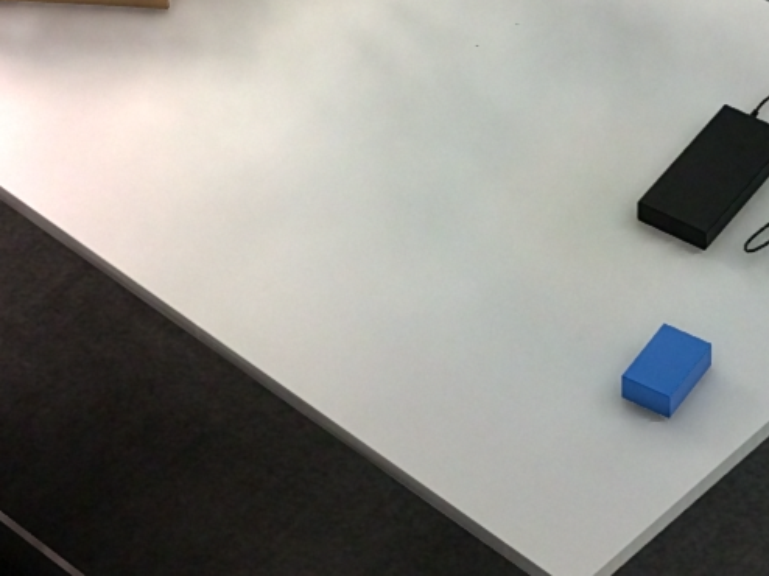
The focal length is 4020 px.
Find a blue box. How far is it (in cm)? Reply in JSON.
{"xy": [674, 363], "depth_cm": 424.2}
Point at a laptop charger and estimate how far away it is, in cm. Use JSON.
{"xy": [752, 147], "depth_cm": 447.5}
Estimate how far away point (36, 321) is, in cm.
535.7
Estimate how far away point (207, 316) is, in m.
4.34
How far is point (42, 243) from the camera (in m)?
5.46
